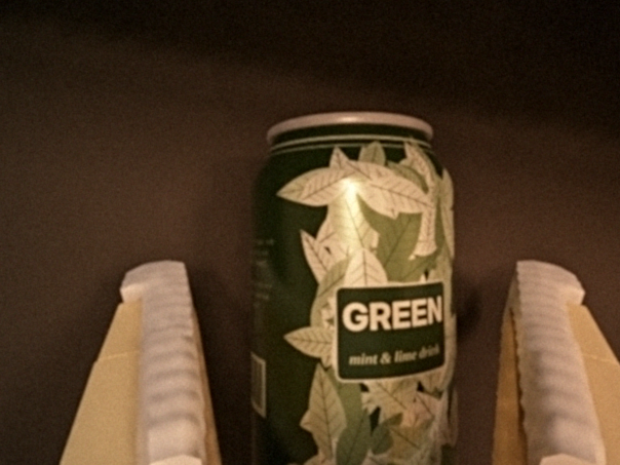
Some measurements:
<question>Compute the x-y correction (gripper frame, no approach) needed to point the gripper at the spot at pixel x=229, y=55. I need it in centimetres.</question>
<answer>4.8 to the left, 6.3 up</answer>
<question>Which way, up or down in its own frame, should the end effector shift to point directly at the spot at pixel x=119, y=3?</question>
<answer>up</answer>
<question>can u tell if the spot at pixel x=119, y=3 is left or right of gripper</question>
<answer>left</answer>
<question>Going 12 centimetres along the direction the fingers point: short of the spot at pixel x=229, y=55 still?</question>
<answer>No.</answer>
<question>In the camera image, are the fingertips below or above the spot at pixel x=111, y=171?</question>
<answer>Below.</answer>
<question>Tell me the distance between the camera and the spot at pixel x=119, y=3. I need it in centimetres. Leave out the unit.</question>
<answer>18.2</answer>
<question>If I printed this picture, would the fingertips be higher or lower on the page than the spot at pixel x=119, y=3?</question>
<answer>Lower.</answer>
